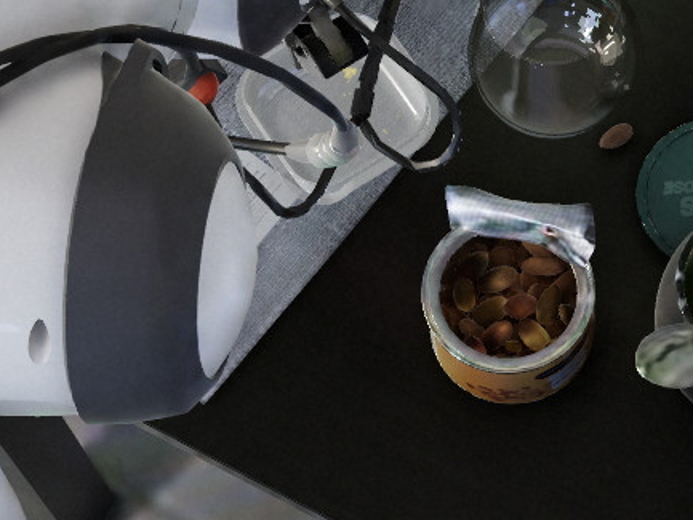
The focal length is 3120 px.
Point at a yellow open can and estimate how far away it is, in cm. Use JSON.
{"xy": [479, 220], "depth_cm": 155.5}
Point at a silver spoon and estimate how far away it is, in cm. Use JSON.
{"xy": [664, 356], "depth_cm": 144.3}
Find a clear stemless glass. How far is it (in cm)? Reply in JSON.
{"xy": [573, 48], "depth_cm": 164.8}
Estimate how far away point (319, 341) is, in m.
1.616
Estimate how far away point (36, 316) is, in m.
0.943
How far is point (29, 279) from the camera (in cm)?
94.1
